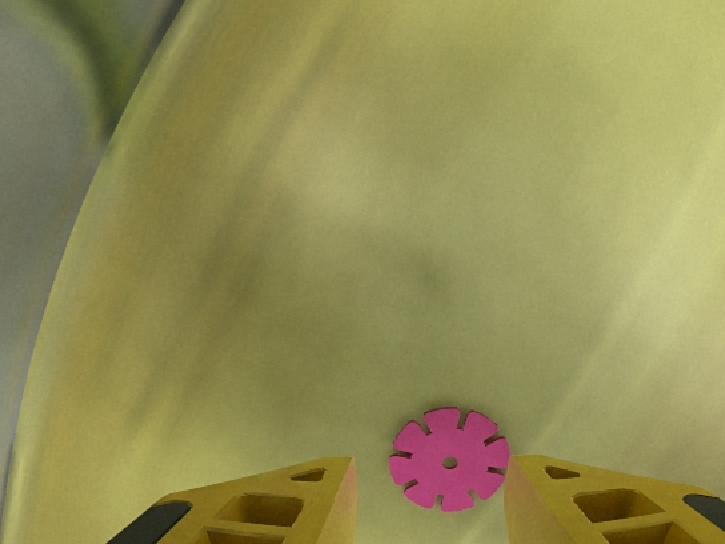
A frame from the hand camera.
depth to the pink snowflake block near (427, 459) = 131 mm
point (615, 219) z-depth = 119 mm
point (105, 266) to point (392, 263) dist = 83 mm
